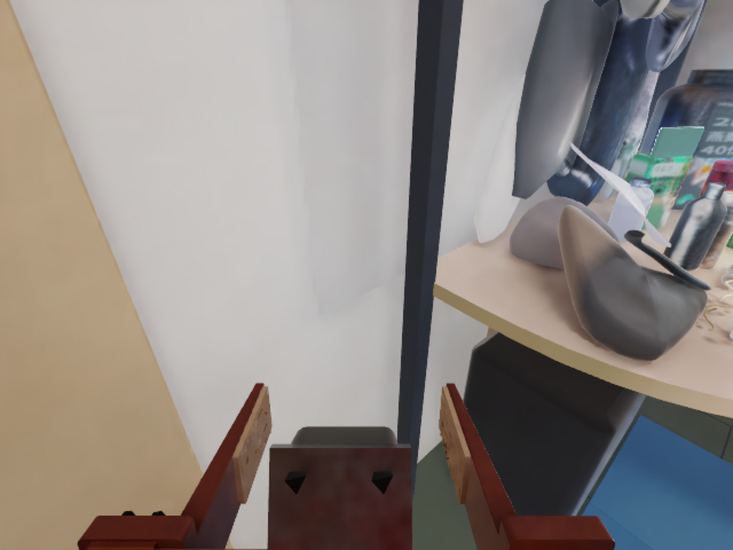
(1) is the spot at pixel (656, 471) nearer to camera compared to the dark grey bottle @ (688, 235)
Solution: No.
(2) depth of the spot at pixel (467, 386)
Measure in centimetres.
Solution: 85.2
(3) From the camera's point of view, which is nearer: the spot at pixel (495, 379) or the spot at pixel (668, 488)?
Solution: spot at pixel (495, 379)
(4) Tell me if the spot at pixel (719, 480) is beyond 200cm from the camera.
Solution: No.
